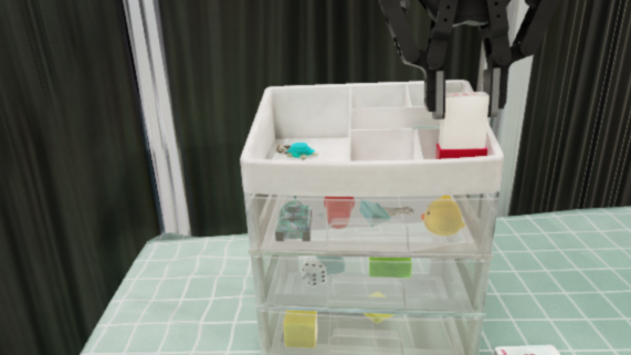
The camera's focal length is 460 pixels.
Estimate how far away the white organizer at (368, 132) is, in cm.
38.4
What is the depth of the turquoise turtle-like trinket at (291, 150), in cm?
48.3
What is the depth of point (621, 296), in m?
0.514
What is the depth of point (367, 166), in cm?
36.4
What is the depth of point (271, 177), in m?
0.384
